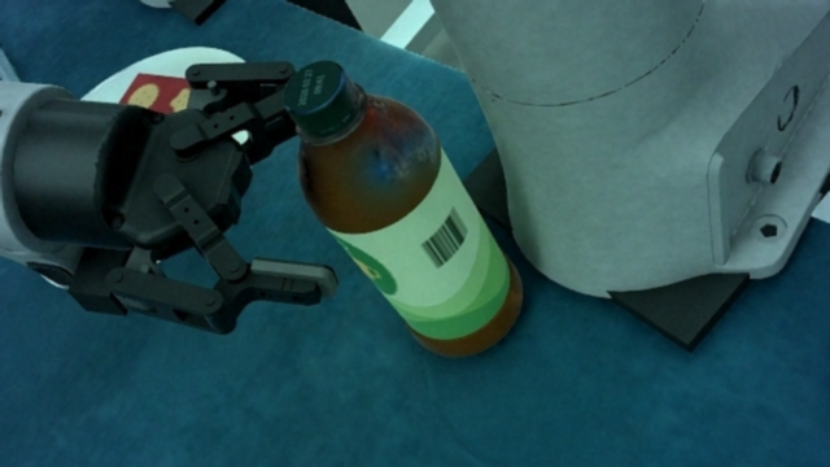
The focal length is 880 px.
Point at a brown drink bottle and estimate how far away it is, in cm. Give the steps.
Pixel: (467, 300)
Endpoints: (356, 262), (464, 185)
Size in the image = √((464 - 356)² + (262 - 185)²) = 133 px
True size ≈ 6.1 cm
Depth = focal length · true size / size in the image = 880 · 6.1 / 133 = 40.4 cm
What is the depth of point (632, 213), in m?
0.41
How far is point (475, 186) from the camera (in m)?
0.53
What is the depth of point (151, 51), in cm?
75.0
